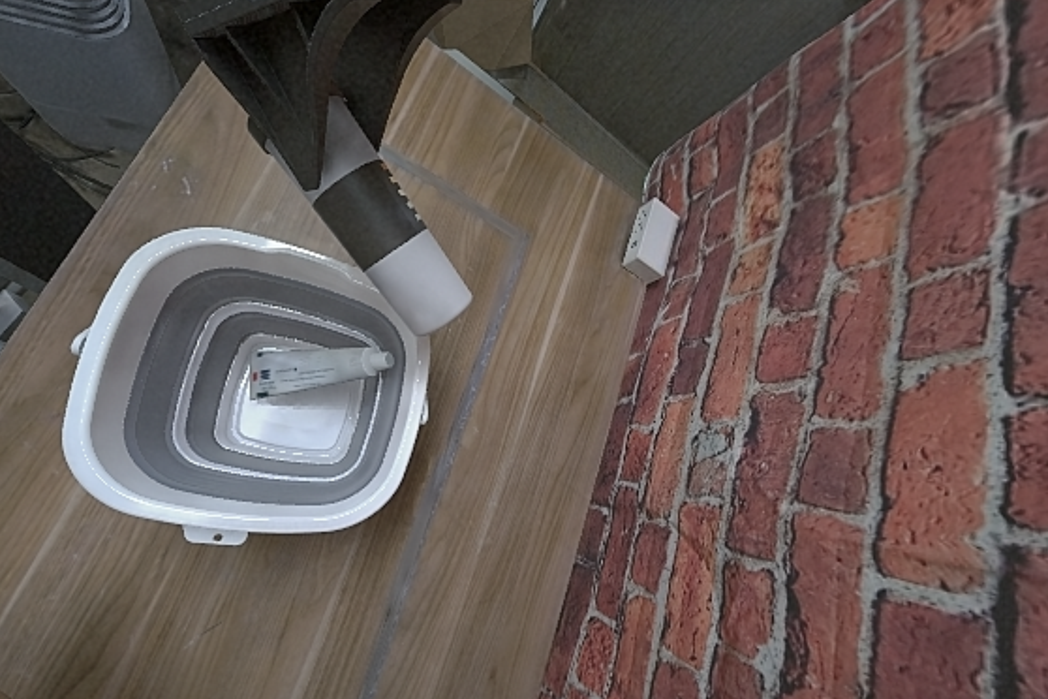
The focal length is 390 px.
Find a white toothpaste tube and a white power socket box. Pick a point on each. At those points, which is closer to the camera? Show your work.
White toothpaste tube: at (348, 365), depth ≈ 41.6 cm
White power socket box: at (652, 256), depth ≈ 73.5 cm
Compare the depths: 41.6 < 73.5
Closer to the camera: white toothpaste tube
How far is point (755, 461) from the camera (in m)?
0.45
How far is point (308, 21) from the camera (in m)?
0.18
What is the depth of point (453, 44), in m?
1.56
